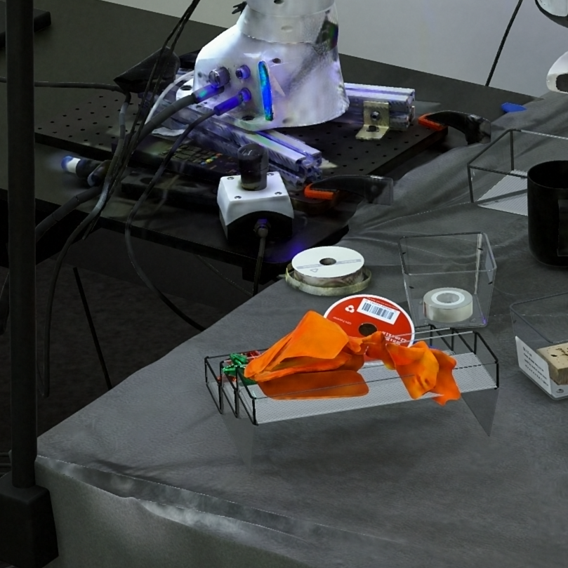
A string stretched from the emergency stop box @ column 255, row 196 to the ribbon roll @ column 311, row 263 would measure 0.13m.
Along the camera's viewing axis, the emergency stop box @ column 255, row 196 is 3.10m out.
Depth comparison of point column 74, row 4 and the ribbon roll @ column 311, row 263: the farther is point column 74, row 4.
The black mug @ column 557, row 219 sits 2.99m from the camera.
In this image, the depth of point column 102, row 474 is roughly 2.63m.
Seen from the camera, point column 142, row 159 lies at a depth of 3.31m.
